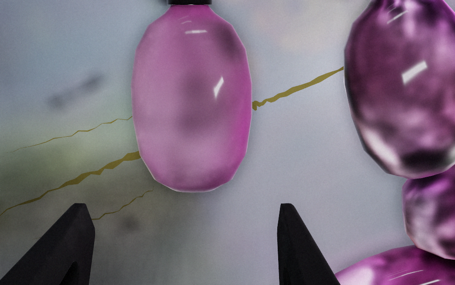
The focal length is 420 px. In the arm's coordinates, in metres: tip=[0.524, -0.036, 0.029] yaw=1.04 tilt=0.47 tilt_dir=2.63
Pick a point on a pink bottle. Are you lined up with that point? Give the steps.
Pink bottle: pixel (201, 68)
Where the gripper would land: (191, 183)
Gap right in the image ≈ 0.004 m
Gap up in the image ≈ 0.038 m
Image right, in the arm's axes = (cos(yaw), sin(yaw)) = (cos(1.04), sin(1.04)) = (0.506, 0.862)
Image up, in the arm's axes = (-sin(yaw), cos(yaw)) = (-0.862, 0.506)
Move = gap right · image right + gap up · image up = 0.004 · (0.506, 0.862) + 0.038 · (-0.862, 0.506) = (-0.031, 0.023) m
Goal = tip + move = (0.524, -0.036) + (-0.031, 0.023) = (0.493, -0.013) m
Length of the move = √((-0.031)² + 0.023²) = 0.039 m
Lined up (within 0.02 m)? 0.039 ≥ 0.02, so no
